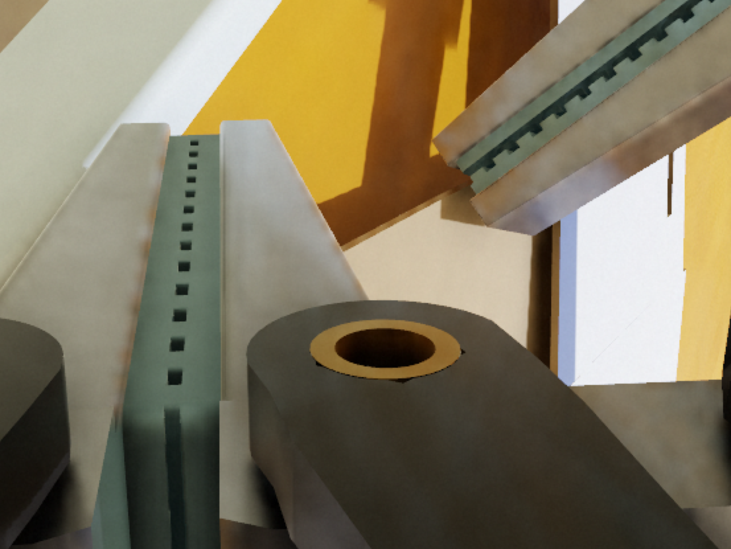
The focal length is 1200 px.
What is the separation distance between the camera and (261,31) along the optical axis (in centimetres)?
15.2

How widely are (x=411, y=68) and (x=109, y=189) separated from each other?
11.1cm

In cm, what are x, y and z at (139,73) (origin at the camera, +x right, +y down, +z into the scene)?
(-2.5, -2.3, 13.5)

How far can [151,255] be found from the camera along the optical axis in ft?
0.257

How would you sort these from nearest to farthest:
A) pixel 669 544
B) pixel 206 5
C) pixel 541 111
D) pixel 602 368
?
pixel 669 544
pixel 206 5
pixel 541 111
pixel 602 368

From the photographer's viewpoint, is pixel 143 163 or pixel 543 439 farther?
pixel 143 163

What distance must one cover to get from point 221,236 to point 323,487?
4.5 cm

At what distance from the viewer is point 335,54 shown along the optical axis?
170 millimetres

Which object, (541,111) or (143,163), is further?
(541,111)

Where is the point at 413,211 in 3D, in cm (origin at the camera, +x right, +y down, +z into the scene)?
(0.7, -0.9, 17.2)

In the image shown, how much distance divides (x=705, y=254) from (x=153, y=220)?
0.389 m

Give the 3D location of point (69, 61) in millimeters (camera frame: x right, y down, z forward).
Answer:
(-35, -25, 140)

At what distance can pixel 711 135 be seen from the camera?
42.2cm

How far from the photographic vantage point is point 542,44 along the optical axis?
0.173 m

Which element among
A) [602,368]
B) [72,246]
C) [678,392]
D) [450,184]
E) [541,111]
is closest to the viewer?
[678,392]

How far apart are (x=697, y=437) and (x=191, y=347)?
1.06 inches

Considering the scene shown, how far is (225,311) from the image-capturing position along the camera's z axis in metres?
0.067

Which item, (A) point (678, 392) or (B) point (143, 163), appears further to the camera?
(B) point (143, 163)

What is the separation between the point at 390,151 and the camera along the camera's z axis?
0.192 meters

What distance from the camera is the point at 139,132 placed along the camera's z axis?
108 mm

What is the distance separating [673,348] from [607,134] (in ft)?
0.540

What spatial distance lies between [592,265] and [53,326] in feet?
0.606

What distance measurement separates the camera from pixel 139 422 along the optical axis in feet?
0.186
